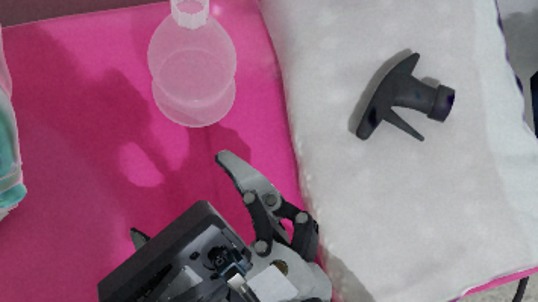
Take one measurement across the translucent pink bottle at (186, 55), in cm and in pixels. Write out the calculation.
True size: about 6.5 cm
Edge pixels: (147, 55), (236, 55)
Size in pixels = 236 - 147 = 89 px
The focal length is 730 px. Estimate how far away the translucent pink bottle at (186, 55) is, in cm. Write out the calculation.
Distance = focal length * true size / size in pixels = 730 * 6.5 / 89 = 53.3 cm
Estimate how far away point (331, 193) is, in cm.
58.5
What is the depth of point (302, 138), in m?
0.598
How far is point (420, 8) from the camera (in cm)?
62.5
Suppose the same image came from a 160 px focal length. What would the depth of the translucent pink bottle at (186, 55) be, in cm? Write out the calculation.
Distance = focal length * true size / size in pixels = 160 * 6.5 / 89 = 11.7 cm
